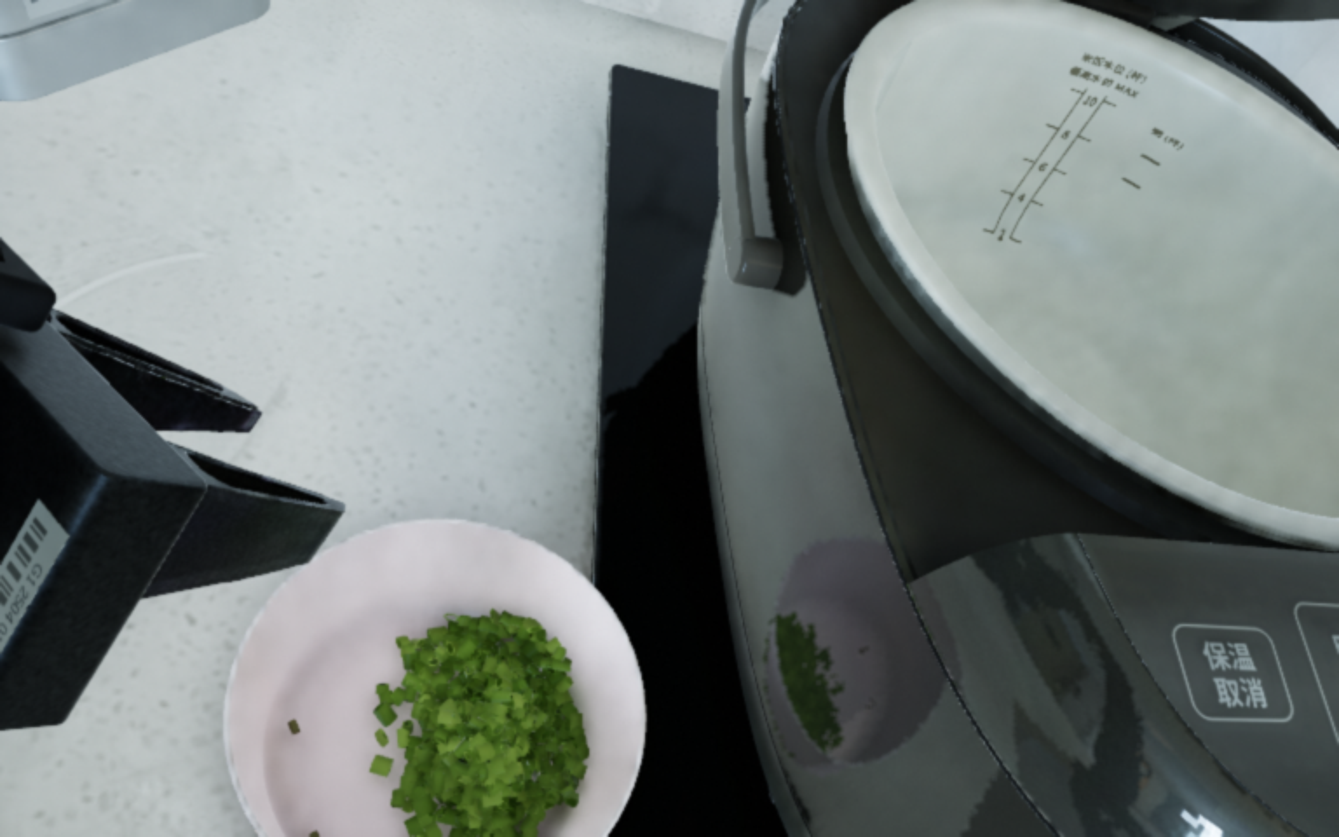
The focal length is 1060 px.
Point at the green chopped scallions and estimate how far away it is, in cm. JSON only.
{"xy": [476, 729], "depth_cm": 33.5}
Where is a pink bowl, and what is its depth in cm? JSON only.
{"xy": [300, 780], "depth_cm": 32.1}
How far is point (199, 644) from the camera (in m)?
0.337
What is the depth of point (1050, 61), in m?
0.404
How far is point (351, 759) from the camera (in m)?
0.329
